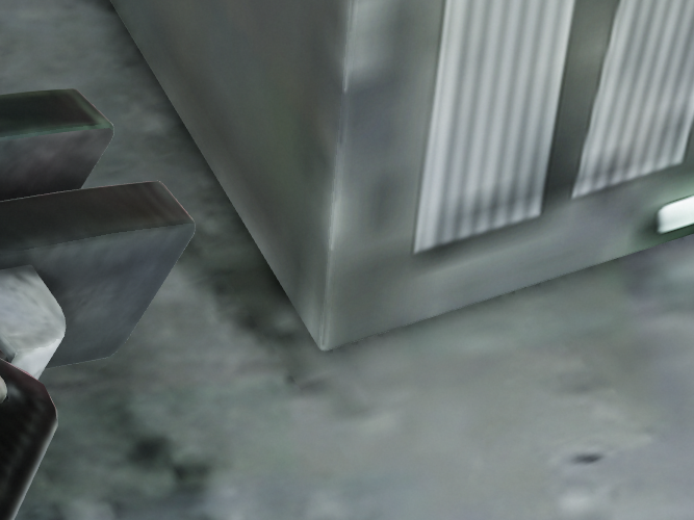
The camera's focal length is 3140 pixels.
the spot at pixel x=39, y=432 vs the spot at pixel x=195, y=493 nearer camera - the spot at pixel x=39, y=432
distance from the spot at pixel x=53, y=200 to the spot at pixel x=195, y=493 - 0.11 meters
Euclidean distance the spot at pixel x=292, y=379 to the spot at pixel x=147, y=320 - 0.02 meters
